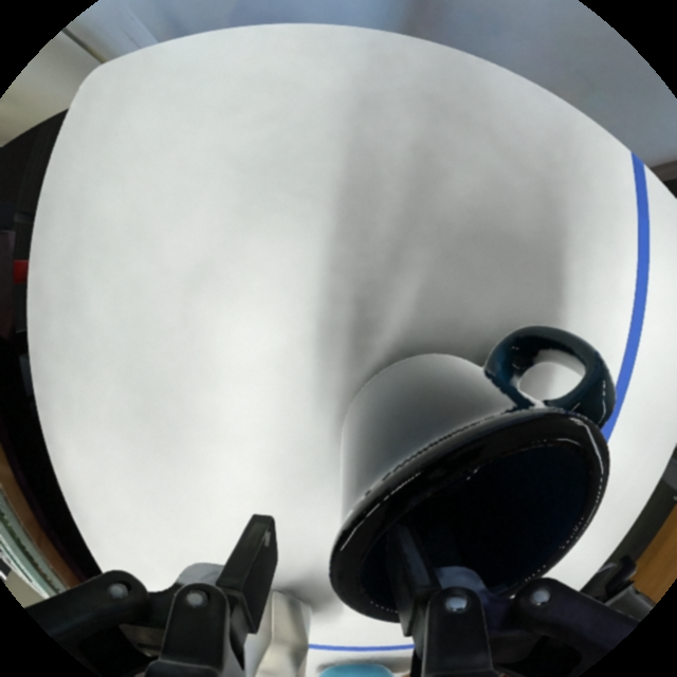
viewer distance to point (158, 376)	14.9 cm
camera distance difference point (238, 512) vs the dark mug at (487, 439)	11.1 cm
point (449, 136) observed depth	12.4 cm
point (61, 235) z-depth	13.1 cm
